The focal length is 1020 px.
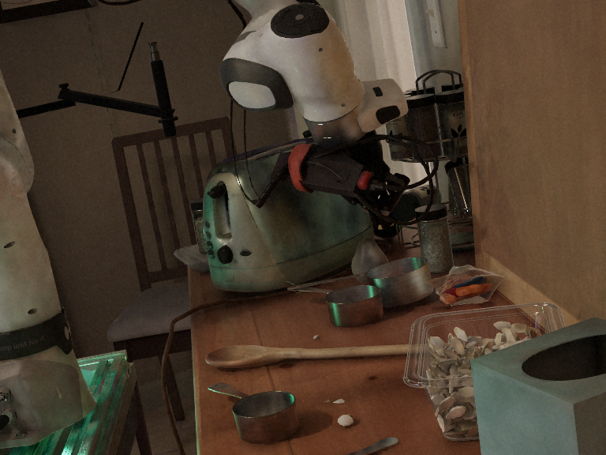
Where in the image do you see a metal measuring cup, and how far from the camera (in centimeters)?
(279, 413), 94.8 centimeters

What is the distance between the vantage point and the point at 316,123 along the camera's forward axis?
128.8cm

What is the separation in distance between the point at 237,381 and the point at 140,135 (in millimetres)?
2134

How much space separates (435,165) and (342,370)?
1.004ft

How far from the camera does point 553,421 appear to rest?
0.640 metres

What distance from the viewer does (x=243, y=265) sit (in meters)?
1.429

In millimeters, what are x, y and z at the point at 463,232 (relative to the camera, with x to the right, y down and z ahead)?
(251, 8, 1589)

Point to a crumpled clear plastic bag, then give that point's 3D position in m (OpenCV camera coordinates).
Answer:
(461, 287), at (0.192, 0.072, 1.230)

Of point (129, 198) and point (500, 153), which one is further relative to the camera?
point (129, 198)

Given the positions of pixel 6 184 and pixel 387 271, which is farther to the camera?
pixel 387 271

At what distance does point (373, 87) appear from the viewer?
52.11 inches

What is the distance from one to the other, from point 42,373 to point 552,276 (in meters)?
0.657

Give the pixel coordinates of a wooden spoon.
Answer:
[218, 356]

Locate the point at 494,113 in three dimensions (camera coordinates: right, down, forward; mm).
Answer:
(227, -135, 1206)

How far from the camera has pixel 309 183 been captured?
1.289 m

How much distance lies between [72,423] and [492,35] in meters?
0.721

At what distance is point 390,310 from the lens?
128.6cm

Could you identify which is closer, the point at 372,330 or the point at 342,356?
the point at 342,356

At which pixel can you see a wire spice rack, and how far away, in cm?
(461, 240), 153.9 cm

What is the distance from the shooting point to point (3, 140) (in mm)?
1290

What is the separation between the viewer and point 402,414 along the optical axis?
96.9 cm

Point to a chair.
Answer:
(145, 325)
